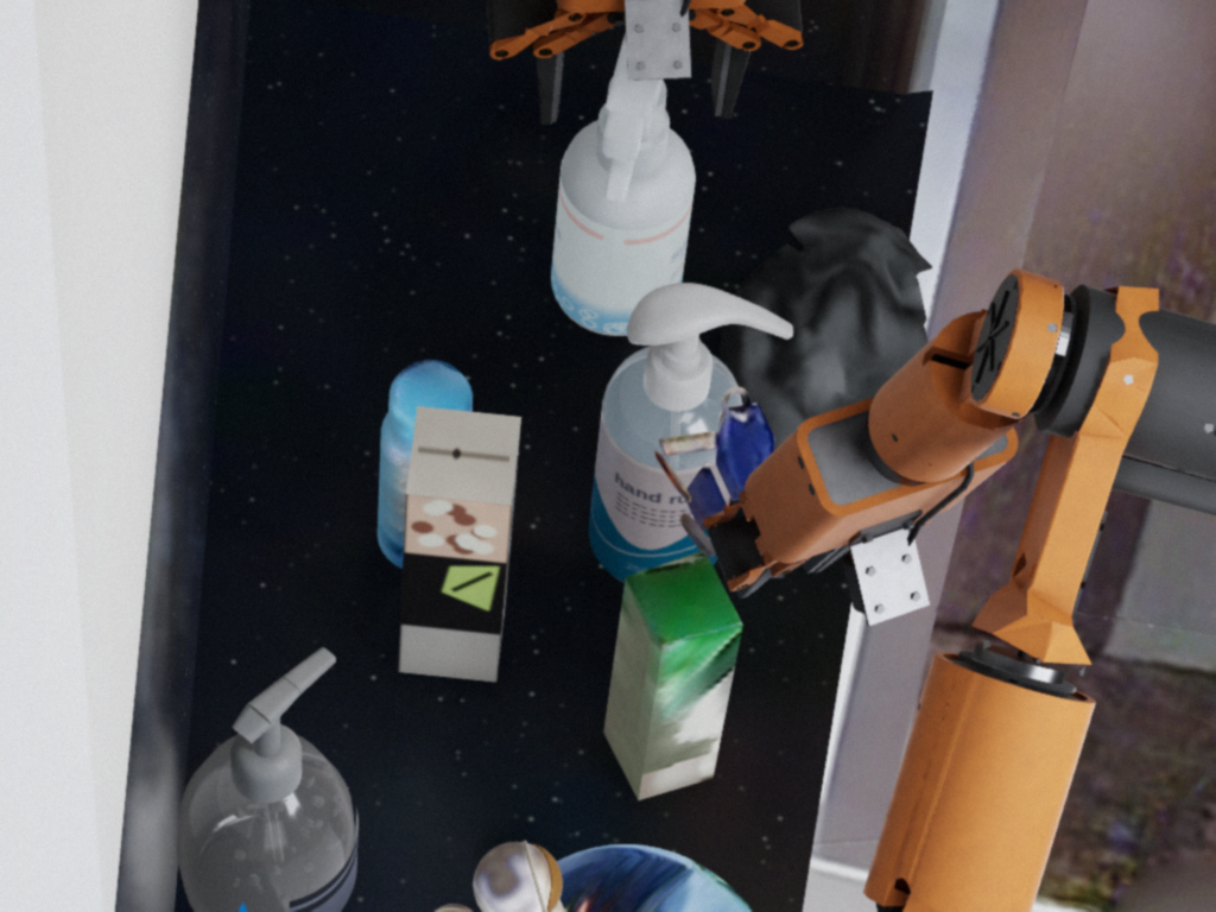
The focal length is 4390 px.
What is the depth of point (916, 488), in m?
1.669
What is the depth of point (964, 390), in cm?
156.8
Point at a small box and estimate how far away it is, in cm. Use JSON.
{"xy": [466, 483], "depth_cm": 193.8}
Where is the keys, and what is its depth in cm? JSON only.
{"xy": [741, 449], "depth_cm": 186.9}
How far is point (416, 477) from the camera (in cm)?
193.8
